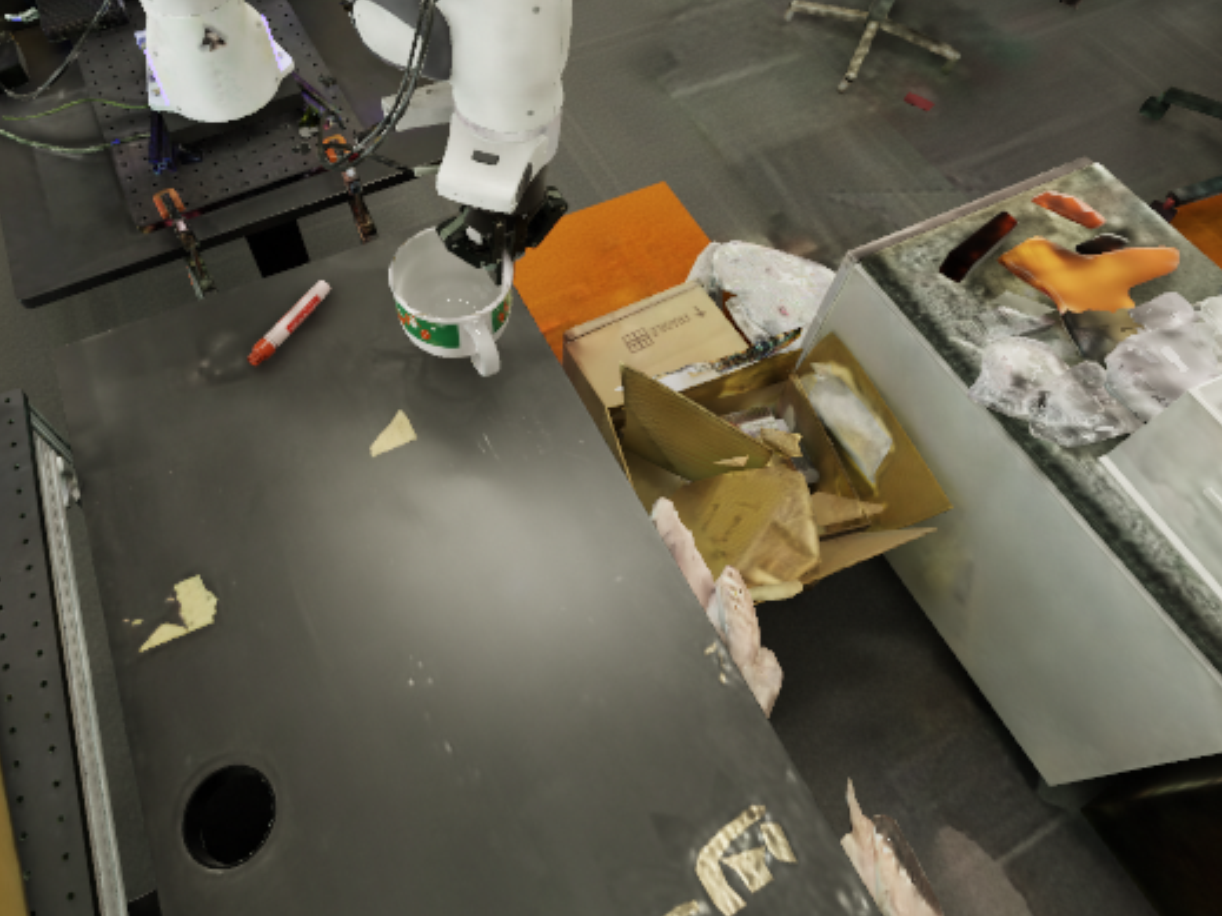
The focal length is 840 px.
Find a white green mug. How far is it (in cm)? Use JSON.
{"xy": [455, 290], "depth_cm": 89.9}
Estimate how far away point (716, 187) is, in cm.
211.2
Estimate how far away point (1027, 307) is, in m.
1.169
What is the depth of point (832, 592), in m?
1.543
